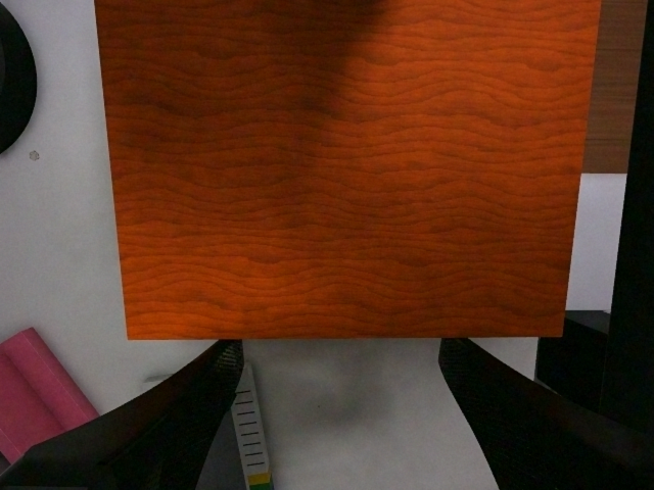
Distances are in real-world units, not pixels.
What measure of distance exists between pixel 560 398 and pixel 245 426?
0.205 m

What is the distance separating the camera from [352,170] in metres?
0.098

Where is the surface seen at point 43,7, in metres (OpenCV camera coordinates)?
(-0.200, -0.167, 0.168)

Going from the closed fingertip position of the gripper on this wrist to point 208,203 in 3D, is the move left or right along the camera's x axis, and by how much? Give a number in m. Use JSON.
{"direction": "left", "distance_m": 0.056}

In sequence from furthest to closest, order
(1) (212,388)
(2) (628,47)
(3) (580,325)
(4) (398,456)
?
(2) (628,47), (3) (580,325), (4) (398,456), (1) (212,388)

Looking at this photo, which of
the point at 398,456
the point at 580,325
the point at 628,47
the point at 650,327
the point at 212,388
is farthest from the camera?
the point at 628,47

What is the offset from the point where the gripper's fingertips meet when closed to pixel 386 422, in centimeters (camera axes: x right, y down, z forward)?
(4.3, 10.0, 8.1)

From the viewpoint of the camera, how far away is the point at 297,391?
0.197 m

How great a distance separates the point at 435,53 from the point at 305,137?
0.198ft

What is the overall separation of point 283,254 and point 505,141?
103mm

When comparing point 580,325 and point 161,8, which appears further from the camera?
point 580,325

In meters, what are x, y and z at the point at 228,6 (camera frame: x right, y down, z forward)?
(-0.037, -0.090, 0.090)

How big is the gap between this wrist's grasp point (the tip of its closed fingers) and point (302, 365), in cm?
9.4

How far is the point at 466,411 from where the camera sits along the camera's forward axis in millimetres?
99

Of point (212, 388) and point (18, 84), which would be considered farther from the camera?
point (18, 84)

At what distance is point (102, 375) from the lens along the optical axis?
7.60 inches

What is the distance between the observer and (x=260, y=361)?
194 mm

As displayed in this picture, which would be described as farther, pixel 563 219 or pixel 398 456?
pixel 398 456

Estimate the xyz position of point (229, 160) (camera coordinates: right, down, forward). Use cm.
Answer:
(-4.0, -3.4, 9.7)

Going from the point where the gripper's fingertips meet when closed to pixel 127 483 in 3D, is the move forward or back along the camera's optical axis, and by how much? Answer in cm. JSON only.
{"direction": "back", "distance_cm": 6.8}

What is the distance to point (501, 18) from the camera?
92 mm

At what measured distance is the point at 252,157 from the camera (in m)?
0.097

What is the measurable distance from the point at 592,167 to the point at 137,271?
1.424 meters

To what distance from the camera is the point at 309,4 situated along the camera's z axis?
0.297 ft

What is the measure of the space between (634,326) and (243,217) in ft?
0.820

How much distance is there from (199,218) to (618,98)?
1.519m

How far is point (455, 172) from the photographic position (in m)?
0.098
